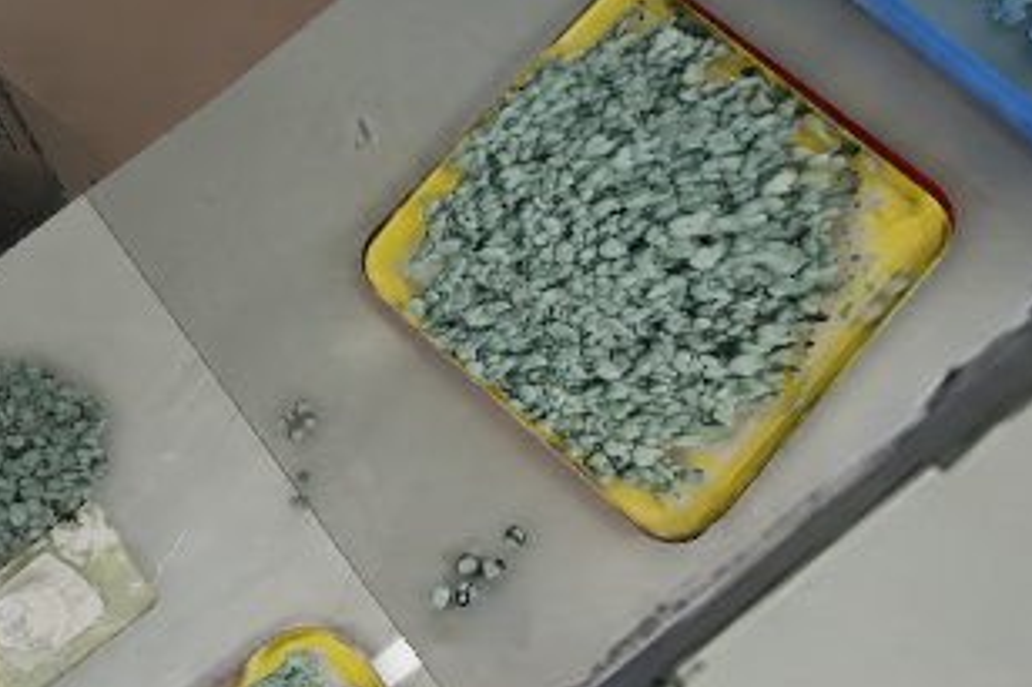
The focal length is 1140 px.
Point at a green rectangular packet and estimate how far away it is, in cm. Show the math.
Location: (5, 681)
Opposite edges: (10, 561), (86, 660)
Apparent size = sqrt((86 - 10)^2 + (660 - 561)^2) = 125 px
True size: about 7.0 cm
Depth = focal length * true size / apparent size = 1140 * 7.0 / 125 = 63.8 cm
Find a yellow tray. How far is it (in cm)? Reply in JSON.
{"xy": [343, 671], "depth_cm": 60.8}
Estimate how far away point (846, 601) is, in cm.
60.0
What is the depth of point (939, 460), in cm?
61.0
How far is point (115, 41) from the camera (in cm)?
151.1
